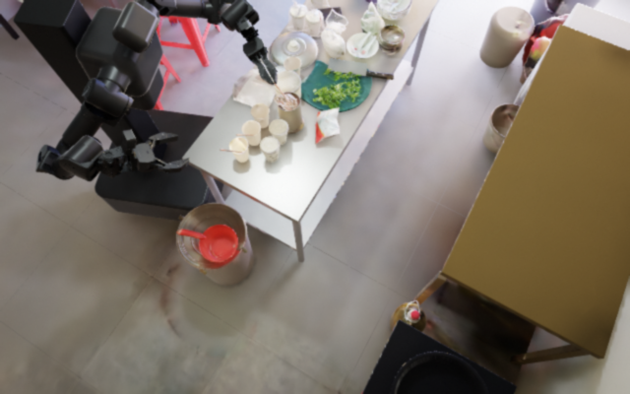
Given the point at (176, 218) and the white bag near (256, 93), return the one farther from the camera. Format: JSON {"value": "point at (176, 218)"}
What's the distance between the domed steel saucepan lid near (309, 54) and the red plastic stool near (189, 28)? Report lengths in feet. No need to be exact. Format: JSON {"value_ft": 4}
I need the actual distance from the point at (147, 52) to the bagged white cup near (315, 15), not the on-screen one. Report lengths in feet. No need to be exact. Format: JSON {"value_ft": 3}
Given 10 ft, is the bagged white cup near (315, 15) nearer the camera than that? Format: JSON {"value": true}
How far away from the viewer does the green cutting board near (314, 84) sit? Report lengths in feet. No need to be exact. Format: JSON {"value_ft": 7}
